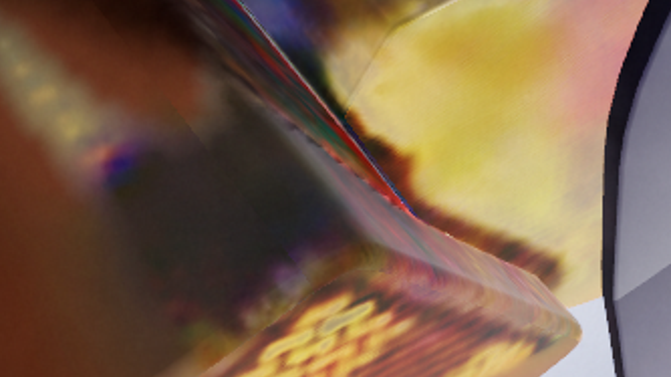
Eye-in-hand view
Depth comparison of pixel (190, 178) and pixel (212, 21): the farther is pixel (212, 21).
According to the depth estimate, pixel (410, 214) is 33 inches from the camera.
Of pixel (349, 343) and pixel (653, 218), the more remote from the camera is pixel (349, 343).
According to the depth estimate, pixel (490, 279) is 35 inches from the camera.
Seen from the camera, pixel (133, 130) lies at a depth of 28 inches.
